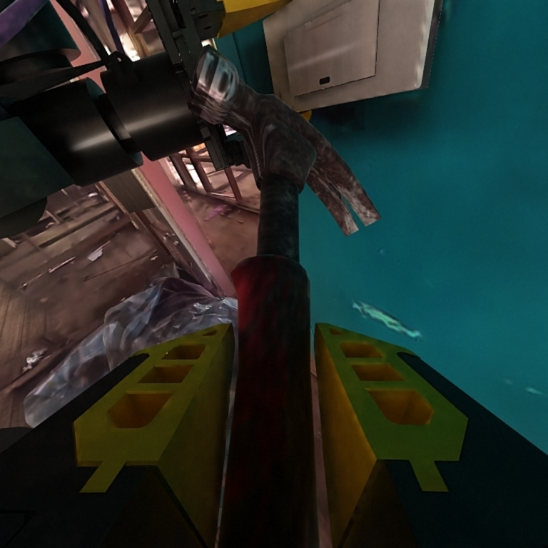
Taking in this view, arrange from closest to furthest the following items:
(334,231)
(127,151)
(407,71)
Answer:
(407,71) → (127,151) → (334,231)

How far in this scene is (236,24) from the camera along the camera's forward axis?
156mm

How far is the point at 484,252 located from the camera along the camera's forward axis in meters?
0.182

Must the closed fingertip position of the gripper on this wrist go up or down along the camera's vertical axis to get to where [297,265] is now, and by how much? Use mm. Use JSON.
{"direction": "up", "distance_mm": 29}

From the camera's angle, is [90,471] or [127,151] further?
[127,151]

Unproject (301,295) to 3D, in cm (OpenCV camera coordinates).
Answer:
(1.1, 0.9, 8.9)

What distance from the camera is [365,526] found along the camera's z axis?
0.041m

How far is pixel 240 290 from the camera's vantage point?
0.086 meters

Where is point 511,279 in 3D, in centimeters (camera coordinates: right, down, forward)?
(19.8, 0.4, 18.1)

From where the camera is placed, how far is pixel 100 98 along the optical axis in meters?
0.149

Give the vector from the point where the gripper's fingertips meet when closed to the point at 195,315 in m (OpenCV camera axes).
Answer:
(-0.424, 0.198, 1.084)

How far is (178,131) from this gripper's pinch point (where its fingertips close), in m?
0.158

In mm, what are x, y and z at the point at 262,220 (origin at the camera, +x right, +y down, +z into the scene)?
(-5, -25, 103)

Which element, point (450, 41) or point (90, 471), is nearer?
point (90, 471)

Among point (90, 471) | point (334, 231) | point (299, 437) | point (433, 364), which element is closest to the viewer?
point (90, 471)

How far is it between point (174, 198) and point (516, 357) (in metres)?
1.385

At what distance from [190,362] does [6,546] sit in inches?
1.48

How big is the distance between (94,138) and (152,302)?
1.310m

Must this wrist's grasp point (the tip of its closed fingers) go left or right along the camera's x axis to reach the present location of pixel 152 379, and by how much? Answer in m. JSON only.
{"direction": "left", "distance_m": 0.033}

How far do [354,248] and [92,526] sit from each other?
0.296 meters

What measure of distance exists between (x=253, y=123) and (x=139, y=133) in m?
0.090

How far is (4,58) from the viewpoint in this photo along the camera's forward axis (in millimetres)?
115

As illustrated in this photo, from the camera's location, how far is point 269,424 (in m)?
0.067

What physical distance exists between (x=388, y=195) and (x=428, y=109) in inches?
2.73

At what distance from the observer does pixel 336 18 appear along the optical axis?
5.07 inches

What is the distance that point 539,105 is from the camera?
0.387 ft

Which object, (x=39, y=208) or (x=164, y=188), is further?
(x=164, y=188)
